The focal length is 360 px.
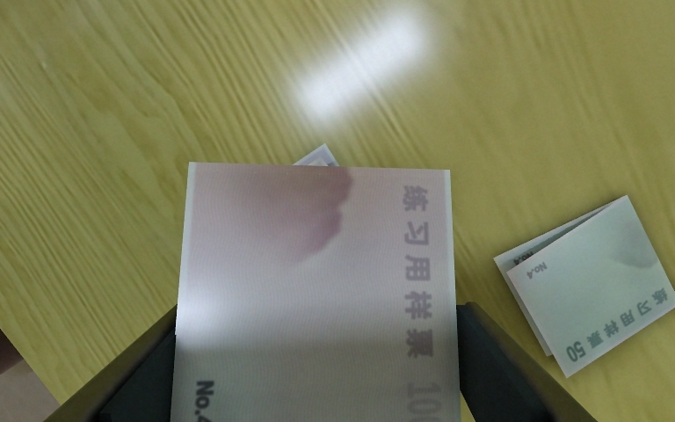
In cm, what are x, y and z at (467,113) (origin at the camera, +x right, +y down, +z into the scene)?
(6.7, -5.0, 18.8)

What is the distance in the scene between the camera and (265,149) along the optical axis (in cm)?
20.6

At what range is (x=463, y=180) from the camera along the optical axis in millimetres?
196

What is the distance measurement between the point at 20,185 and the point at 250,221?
0.23 metres

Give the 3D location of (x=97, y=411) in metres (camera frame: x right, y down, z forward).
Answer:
(-0.043, 0.036, 0.065)

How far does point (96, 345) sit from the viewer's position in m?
0.25

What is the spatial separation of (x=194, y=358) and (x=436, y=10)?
0.599ft

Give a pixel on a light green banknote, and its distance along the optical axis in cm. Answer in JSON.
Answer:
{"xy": [592, 312], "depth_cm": 18.9}

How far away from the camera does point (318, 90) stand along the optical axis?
19.5cm

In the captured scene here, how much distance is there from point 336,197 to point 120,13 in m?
0.19

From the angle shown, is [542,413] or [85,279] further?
[85,279]

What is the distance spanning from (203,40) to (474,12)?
141mm

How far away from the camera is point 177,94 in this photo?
8.11 inches

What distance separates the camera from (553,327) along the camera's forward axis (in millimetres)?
188

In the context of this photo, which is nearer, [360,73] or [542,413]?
[542,413]

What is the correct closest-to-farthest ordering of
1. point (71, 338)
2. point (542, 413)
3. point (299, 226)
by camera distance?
point (542, 413), point (299, 226), point (71, 338)

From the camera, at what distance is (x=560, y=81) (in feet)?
0.59

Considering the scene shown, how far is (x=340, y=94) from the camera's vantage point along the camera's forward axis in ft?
0.64
